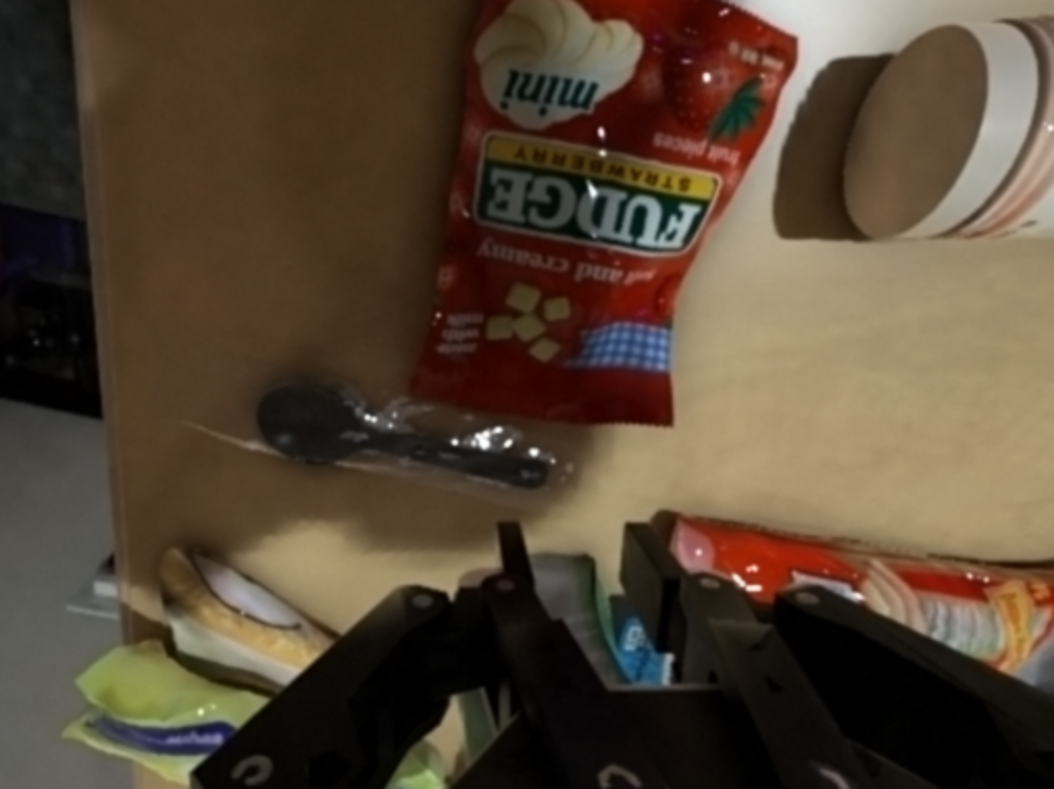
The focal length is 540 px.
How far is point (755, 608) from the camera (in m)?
0.120
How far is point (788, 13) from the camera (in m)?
0.170
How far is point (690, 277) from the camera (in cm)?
21.0
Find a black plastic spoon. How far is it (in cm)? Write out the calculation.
Pixel: (286, 425)
Opposite edges: (152, 374), (574, 490)
Apparent size = sqrt((574 - 152)**2 + (490 - 374)**2) = 438 px
True size ~ 19.3 cm
Depth = focal length * true size / apparent size = 540 * 19.3 / 438 = 23.8 cm
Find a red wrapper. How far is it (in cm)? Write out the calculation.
Pixel: (592, 250)
Opposite edges: (456, 170), (716, 221)
Apparent size = sqrt((716 - 456)**2 + (221 - 170)**2) = 265 px
True size ~ 9.1 cm
Depth = focal length * true size / apparent size = 540 * 9.1 / 265 = 18.5 cm
